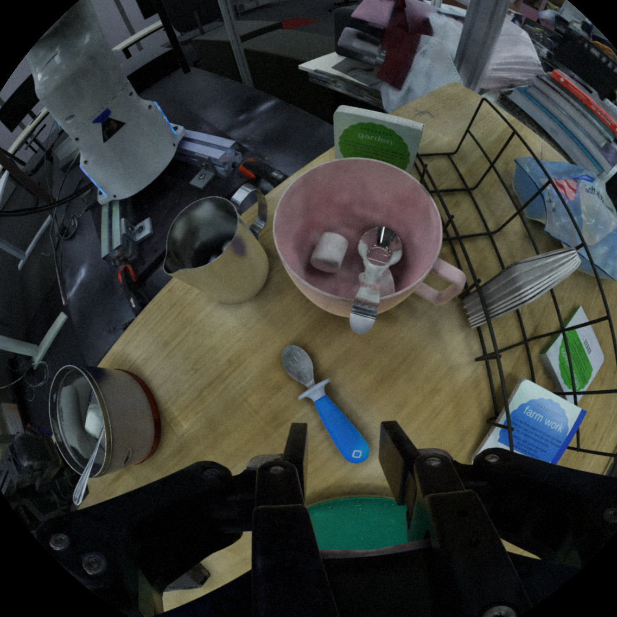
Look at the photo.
- Determine the lateral and vertical displacement of the end effector required to align it with the black wire rack located at x=476, y=281 in the tool frame.
- 4.8 inches to the right, then 3.3 inches up
- Would the gripper still be short of the blue handled utensil located at x=354, y=450 after advancing 9 inches in the direction it points? Reply YES or NO.
- NO
- How much further along its pointing direction must the tool tip go to reach the level of the metal jug located at x=193, y=245?
- 4.8 inches
- Is the silver utensil located at x=378, y=242 less than 10 inches from where the fingers end? Reply YES or NO.
- YES
- Determine if the end effector, advanced 5.7 inches along its pointing direction, would still be short of the black wire rack located at x=476, y=281. Reply YES or NO.
- NO
